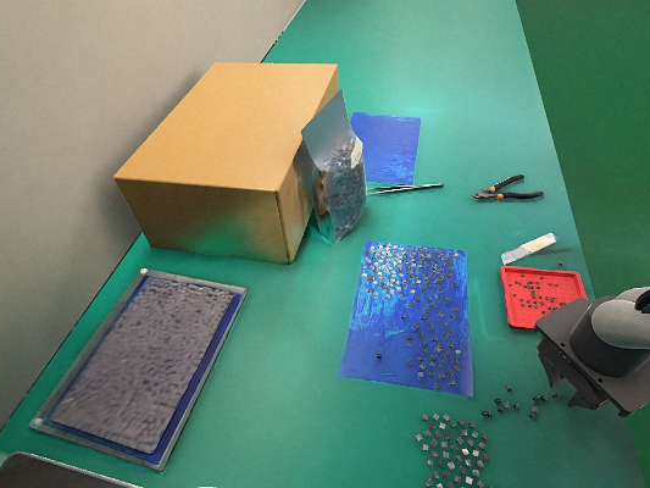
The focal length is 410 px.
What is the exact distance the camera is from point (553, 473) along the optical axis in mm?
426

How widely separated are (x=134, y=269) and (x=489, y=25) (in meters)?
1.176

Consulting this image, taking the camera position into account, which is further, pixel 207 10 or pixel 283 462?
pixel 207 10

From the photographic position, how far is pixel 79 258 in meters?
0.573

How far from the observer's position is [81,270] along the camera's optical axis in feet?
1.894

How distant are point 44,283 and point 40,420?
0.168 metres

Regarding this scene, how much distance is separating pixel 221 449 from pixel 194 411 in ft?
0.191

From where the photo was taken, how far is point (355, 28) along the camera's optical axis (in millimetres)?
1273

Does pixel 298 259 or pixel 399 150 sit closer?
pixel 298 259

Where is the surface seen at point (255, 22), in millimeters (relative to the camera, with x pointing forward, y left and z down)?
(1089, 188, -593)

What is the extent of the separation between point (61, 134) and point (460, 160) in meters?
0.655

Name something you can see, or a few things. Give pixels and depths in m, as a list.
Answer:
- tweezers (403, 190): 0.729 m
- rectangular panel (153, 351): 0.528 m
- red tray (520, 315): 0.548 m
- brown cardboard box (243, 162): 0.568 m

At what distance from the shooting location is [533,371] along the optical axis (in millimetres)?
499

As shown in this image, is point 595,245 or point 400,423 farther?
point 595,245

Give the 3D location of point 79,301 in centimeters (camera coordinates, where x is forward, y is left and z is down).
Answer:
(58.2, 36.0, 8.5)

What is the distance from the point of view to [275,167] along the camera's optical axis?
1.820 ft

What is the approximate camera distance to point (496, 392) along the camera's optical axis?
1.589 feet

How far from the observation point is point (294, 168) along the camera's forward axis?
57.7 cm
